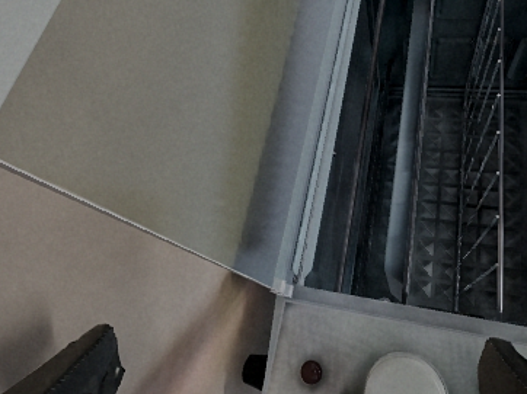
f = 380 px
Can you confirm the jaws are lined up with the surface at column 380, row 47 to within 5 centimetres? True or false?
False.
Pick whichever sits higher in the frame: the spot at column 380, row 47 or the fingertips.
The spot at column 380, row 47.
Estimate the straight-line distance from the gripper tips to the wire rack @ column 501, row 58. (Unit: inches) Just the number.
10.9
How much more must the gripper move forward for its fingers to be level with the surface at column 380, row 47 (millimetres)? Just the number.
440
